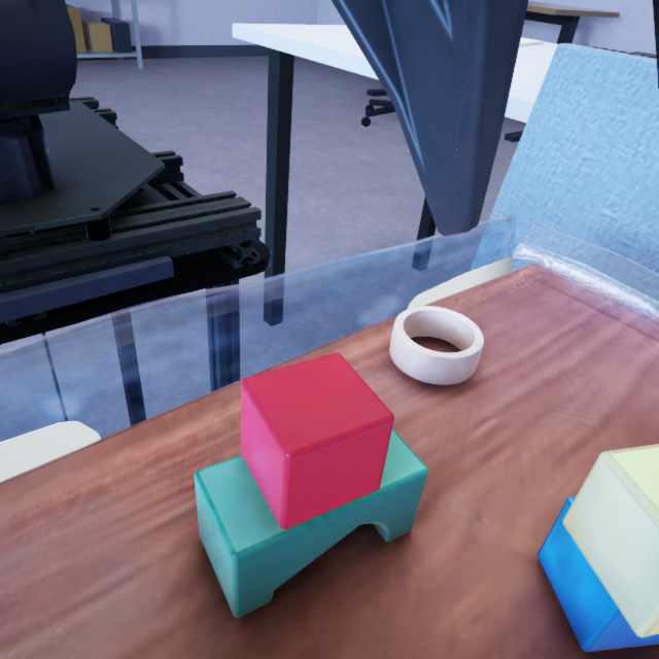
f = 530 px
<question>Which is the far one, the red cube at column 314, row 447 or the ring? Tell me briefly.</question>
<answer>That would be the ring.</answer>
<question>Width of the ring please. Tell me briefly.</question>
<answer>I'd put it at 0.039 metres.</answer>
